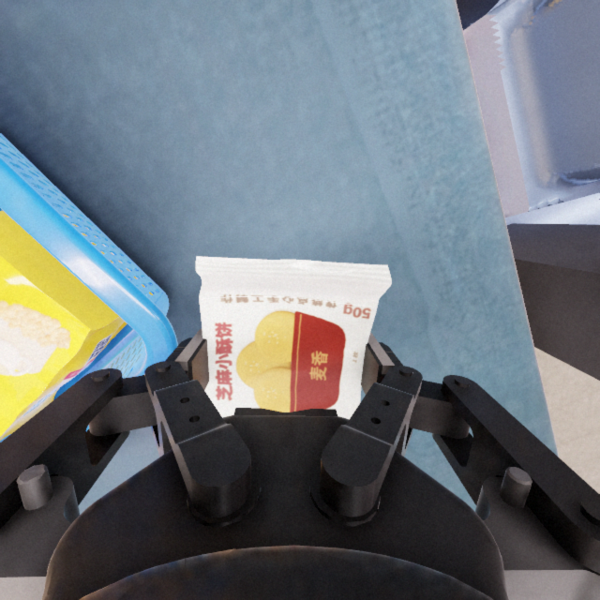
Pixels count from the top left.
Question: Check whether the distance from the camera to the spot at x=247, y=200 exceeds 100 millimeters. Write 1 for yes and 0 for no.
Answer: 1

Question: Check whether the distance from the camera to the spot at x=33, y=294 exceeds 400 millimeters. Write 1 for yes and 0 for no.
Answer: 0

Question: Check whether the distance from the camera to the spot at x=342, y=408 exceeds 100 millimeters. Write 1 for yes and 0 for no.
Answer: 1

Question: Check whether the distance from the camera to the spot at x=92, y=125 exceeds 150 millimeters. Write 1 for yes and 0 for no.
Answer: 1

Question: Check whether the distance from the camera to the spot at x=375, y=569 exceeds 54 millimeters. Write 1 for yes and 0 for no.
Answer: 0

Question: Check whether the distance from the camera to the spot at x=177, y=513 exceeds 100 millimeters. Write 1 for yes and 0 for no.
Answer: 0

